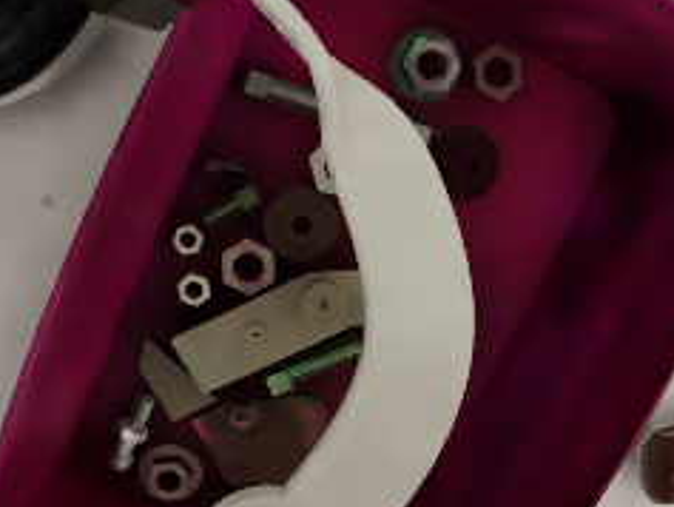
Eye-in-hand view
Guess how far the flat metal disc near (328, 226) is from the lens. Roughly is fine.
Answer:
20 cm
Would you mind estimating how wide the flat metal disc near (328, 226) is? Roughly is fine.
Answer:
2 cm
